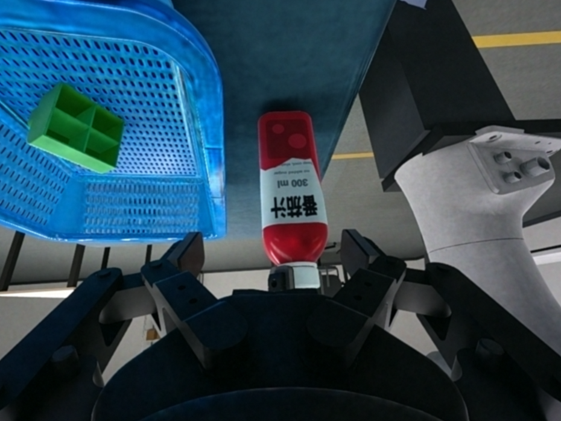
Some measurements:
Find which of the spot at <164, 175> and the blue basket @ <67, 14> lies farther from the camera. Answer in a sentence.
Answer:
Looking at the spot at <164, 175> and the blue basket @ <67, 14>, the one further back is the spot at <164, 175>.
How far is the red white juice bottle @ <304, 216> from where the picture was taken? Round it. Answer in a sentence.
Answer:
The range from the camera to the red white juice bottle @ <304, 216> is 21 centimeters.
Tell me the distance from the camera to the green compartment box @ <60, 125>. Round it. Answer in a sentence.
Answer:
The camera is separated from the green compartment box @ <60, 125> by 23 centimeters.
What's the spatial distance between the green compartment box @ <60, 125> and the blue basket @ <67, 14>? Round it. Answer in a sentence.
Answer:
distance from the green compartment box @ <60, 125> to the blue basket @ <67, 14> is roughly 19 centimeters
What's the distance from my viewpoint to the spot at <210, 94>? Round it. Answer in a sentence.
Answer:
From the viewpoint of this photo, the spot at <210, 94> is 13 centimeters away.
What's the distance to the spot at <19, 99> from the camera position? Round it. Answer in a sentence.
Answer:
The distance between the lens and the spot at <19, 99> is 23 centimeters.
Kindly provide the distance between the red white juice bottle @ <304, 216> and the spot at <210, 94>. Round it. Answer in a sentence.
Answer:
The Euclidean distance from the red white juice bottle @ <304, 216> to the spot at <210, 94> measures 12 centimeters.
